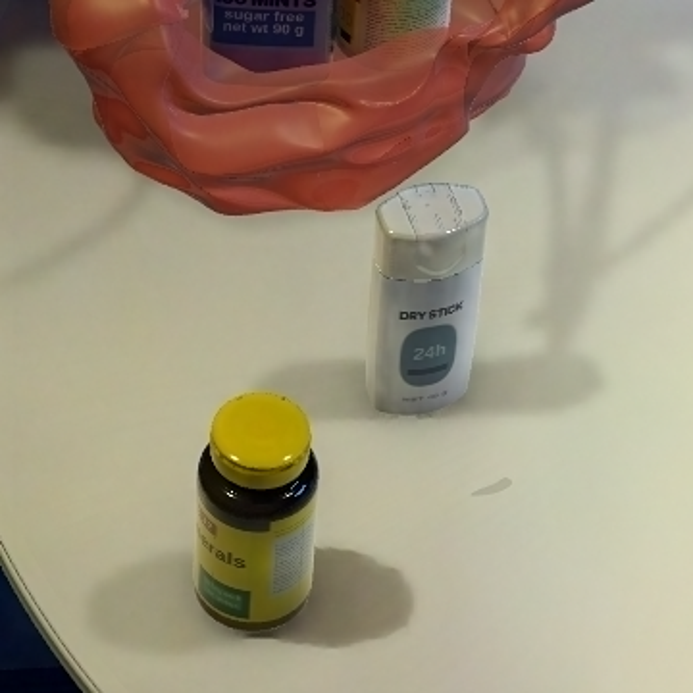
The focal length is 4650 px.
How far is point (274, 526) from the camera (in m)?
1.890
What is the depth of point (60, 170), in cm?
210.4
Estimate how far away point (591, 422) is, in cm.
203.8
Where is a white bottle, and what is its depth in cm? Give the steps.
Position in the image: (405, 339)
Edges: (366, 331), (475, 339)
Apparent size = √((475 - 366)² + (339 - 331)²) = 109 px
True size ≈ 4.8 cm
Depth = focal length · true size / apparent size = 4650 · 4.8 / 109 = 204.8 cm
